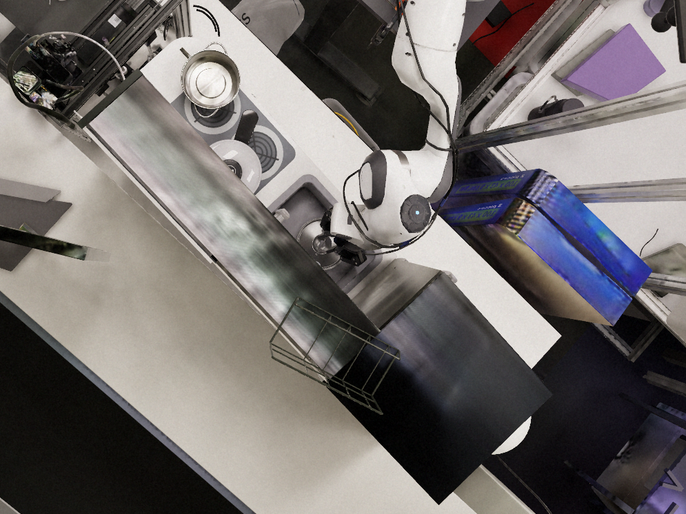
- foreground pick, pixel (269, 110) vs the wire basket at pixel (349, 333): the wire basket at pixel (349, 333)
- depth at pixel (522, 350): 239 centimetres
- depth order the silver metal pan at pixel (209, 67) vs the lilac box at pixel (624, 53) - farther: the lilac box
- further back: the black box at pixel (453, 386) or pixel (185, 415): pixel (185, 415)
- depth of pixel (16, 80): 160 centimetres
- pixel (258, 251) range from camera: 135 centimetres
- larger camera distance pixel (498, 187) or pixel (258, 113): pixel (498, 187)
